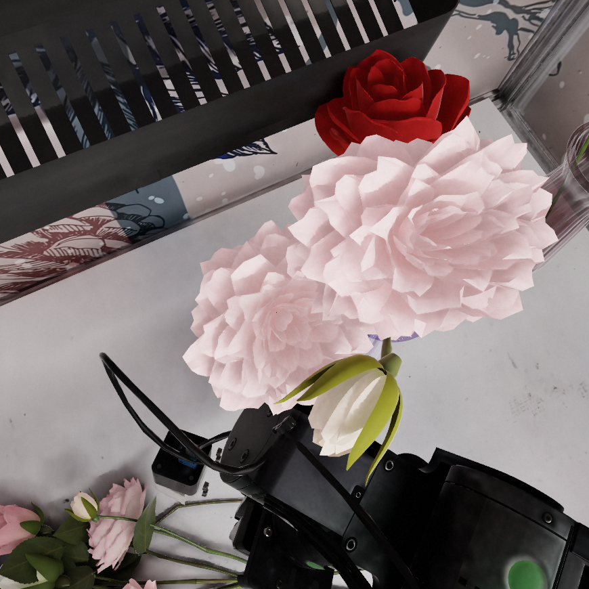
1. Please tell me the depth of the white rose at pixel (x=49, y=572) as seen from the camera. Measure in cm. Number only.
43.4
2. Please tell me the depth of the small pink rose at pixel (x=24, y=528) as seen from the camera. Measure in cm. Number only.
44.3
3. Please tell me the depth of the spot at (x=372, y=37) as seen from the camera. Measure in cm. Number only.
28.5
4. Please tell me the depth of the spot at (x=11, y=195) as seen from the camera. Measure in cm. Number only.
20.2
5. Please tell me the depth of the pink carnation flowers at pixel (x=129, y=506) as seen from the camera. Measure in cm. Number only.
46.3
